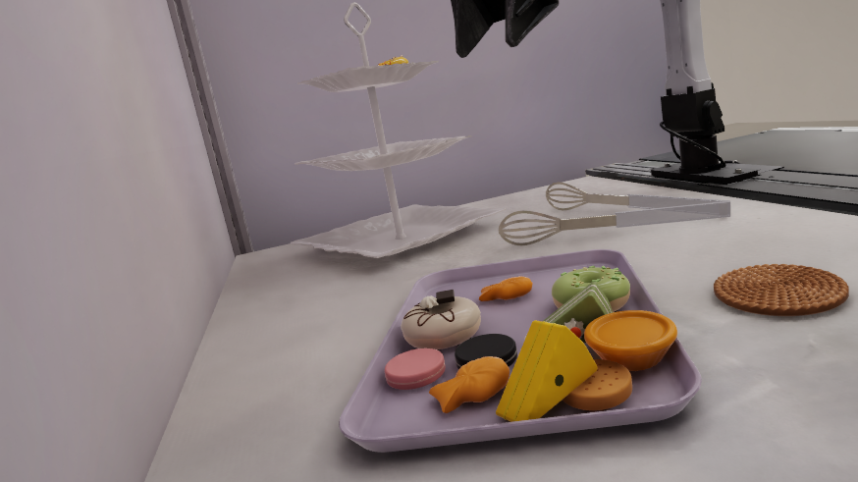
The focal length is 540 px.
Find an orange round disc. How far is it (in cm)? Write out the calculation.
Position in the image: (627, 333)
Endpoints: (585, 340), (674, 340)
Size in pixels = 674 − 585 = 89 px
Actual size ≈ 5.9 cm
Depth = focal length × actual size ÷ size in pixels = 540 × 5.9 ÷ 89 = 35.8 cm
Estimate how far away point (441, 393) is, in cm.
35.5
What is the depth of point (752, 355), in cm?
36.4
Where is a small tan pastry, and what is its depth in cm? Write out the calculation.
Position in the image: (603, 394)
Endpoints: (587, 378), (619, 404)
Size in pixels = √((619 − 587)² + (404 − 378)²) = 41 px
Actual size ≈ 2.5 cm
Depth = focal length × actual size ÷ size in pixels = 540 × 2.5 ÷ 41 = 32.9 cm
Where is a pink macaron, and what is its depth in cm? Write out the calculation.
Position in the image: (416, 373)
Endpoints: (384, 376), (444, 361)
Size in pixels = √((444 − 384)² + (376 − 361)²) = 62 px
Actual size ≈ 4.4 cm
Depth = focal length × actual size ÷ size in pixels = 540 × 4.4 ÷ 62 = 38.3 cm
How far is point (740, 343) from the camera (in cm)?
38.3
